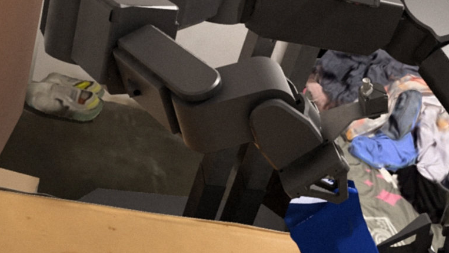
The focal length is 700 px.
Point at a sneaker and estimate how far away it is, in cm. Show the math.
Pixel: (43, 92)
Edge pixels: (61, 116), (67, 86)
Apparent size = √((67 - 61)² + (116 - 86)²) = 31 px
True size ≈ 10.8 cm
Depth = focal length × true size / apparent size = 700 × 10.8 / 31 = 243.9 cm
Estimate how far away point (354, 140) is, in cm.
200.6
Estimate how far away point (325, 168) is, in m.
0.69
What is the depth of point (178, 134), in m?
0.72
